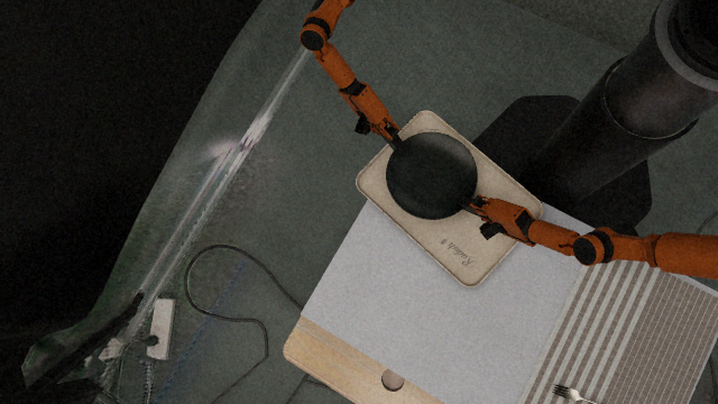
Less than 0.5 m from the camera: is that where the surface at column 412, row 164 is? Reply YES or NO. NO.
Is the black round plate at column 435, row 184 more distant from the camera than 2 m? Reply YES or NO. NO.
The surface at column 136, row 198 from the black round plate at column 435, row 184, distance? I get 1.09 m.
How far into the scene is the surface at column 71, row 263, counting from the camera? Close to 1.46 m.
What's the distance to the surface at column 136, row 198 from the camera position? About 1.68 m.
